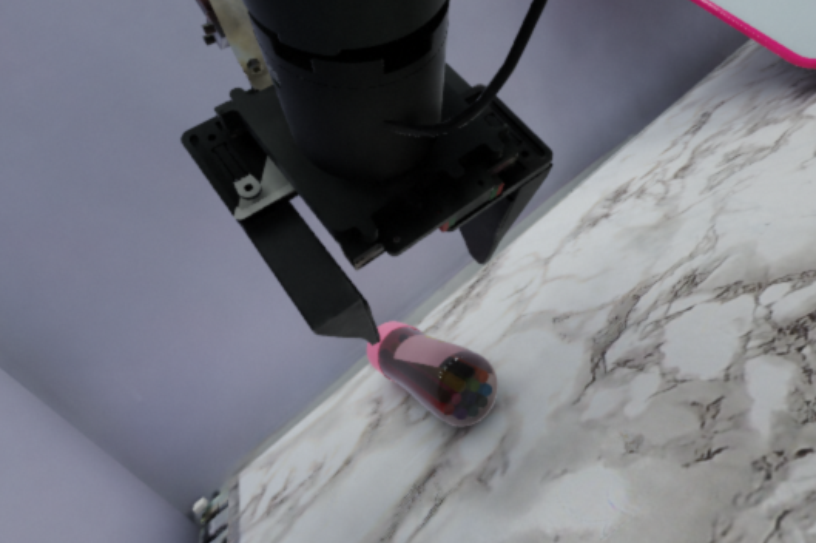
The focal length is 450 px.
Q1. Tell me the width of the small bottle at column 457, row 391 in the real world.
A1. I'd estimate 3.9 centimetres.

